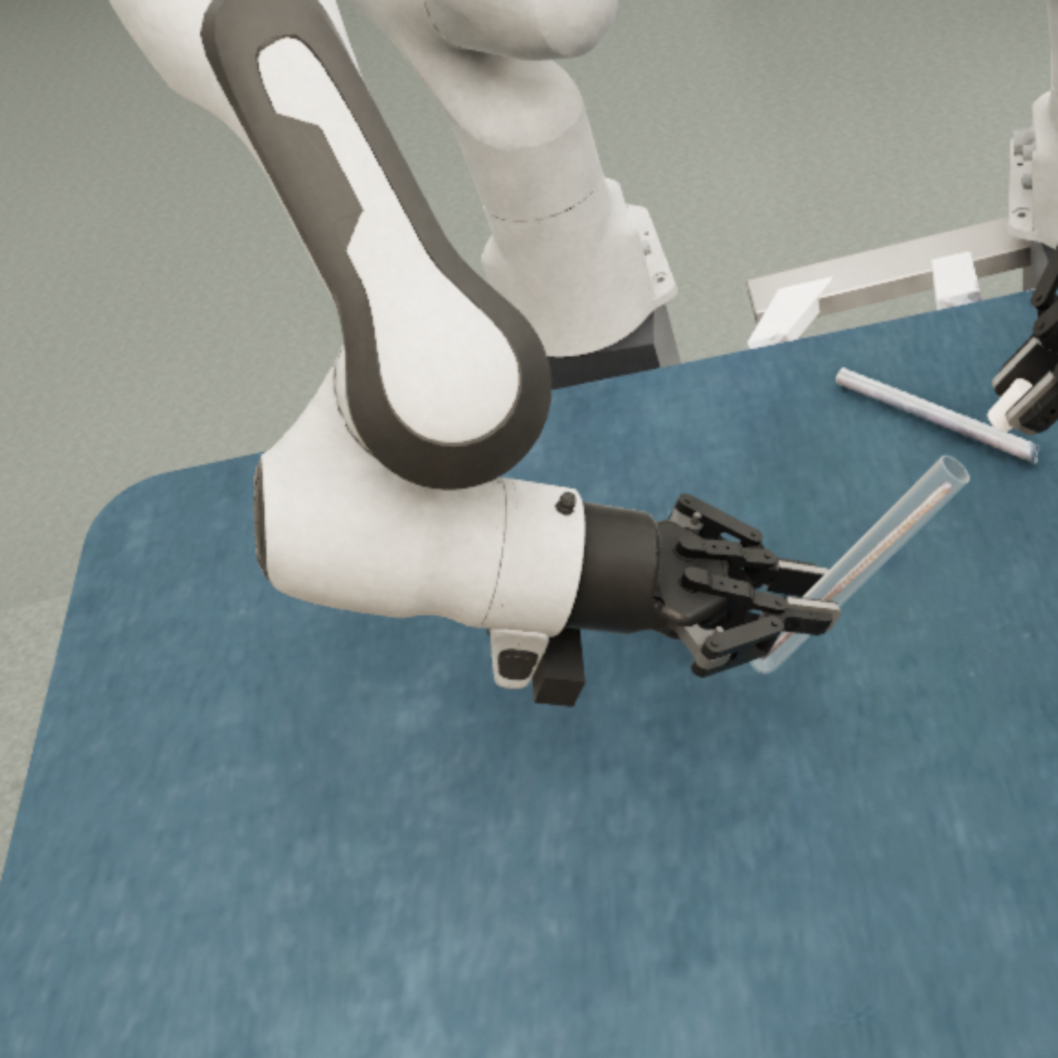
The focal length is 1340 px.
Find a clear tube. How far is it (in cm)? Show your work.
Location: (842, 585)
Opposite edges: (824, 600), (960, 463)
Size in the image = sqrt((960 - 824)^2 + (600 - 463)^2) = 193 px
Real size ≈ 12.0 cm
Depth = focal length * real size / size in the image = 1340 * 12.0 / 193 = 83.3 cm
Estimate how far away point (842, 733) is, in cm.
91.0
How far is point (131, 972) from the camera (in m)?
0.897
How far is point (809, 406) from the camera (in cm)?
113.0
